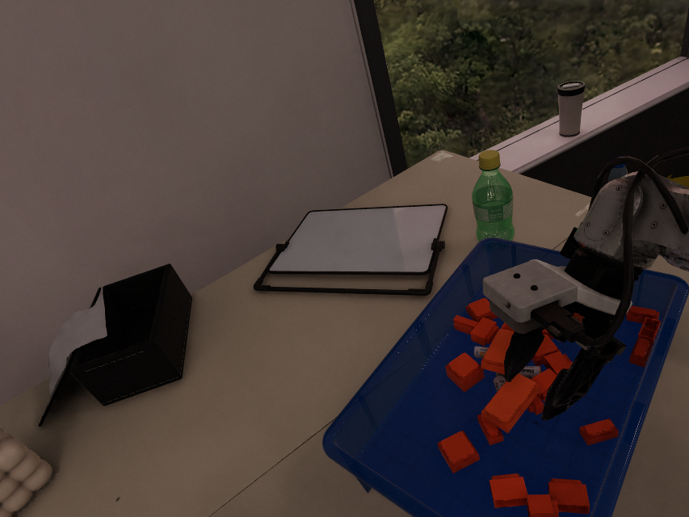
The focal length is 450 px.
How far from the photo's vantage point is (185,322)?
2.463 feet

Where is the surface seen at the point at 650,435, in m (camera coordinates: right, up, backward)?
(0.300, -0.173, -0.431)

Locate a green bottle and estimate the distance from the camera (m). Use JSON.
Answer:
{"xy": [493, 208], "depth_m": 0.643}

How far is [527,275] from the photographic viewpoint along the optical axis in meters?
0.341

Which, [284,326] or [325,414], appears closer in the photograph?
[325,414]

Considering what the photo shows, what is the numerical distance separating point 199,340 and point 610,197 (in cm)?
61.3

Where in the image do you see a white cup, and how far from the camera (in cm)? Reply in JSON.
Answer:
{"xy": [572, 104], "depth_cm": 148.2}

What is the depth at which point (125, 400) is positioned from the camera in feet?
2.184

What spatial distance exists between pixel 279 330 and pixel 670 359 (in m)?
0.506

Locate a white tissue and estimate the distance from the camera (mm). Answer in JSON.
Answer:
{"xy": [79, 336], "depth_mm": 664}

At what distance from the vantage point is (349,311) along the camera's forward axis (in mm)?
685

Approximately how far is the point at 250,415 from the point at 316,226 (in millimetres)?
416

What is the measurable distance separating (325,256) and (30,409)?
0.516 m

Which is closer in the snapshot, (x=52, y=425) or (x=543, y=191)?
(x=52, y=425)

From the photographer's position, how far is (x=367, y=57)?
1083 millimetres

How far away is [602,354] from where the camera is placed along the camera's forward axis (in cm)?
34.2

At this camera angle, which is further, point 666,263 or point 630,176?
point 666,263

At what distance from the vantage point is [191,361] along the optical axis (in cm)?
69.3

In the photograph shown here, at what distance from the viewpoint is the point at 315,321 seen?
27.06 inches

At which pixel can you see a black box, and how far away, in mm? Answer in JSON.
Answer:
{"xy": [132, 322], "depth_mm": 805}

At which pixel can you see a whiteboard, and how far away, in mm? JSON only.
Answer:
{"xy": [388, 228], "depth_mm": 822}

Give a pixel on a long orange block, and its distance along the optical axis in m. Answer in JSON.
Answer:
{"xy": [510, 406], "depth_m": 0.458}

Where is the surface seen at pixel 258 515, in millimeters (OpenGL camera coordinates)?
(-91, -271, -477)
